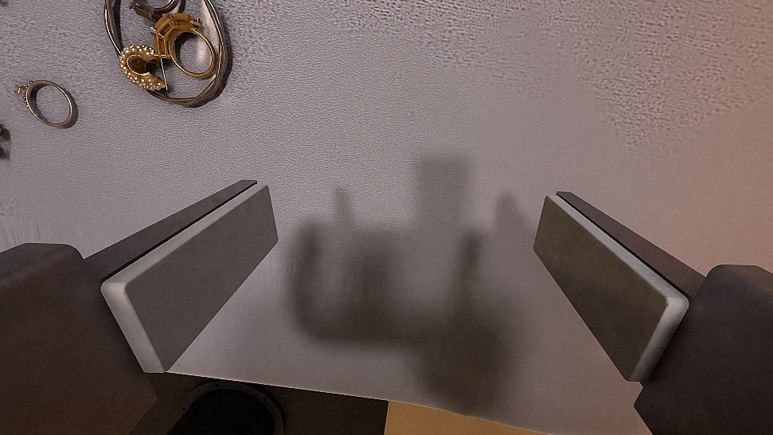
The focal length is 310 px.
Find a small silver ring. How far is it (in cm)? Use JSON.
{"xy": [25, 93], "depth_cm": 14.6}
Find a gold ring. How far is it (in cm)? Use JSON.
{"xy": [169, 29], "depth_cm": 13.4}
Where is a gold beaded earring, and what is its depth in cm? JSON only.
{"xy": [136, 52], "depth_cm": 13.4}
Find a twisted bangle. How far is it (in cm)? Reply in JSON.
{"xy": [213, 12], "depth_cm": 13.4}
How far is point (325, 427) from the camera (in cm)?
61.5
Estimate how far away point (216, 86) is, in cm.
14.5
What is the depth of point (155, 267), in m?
0.048
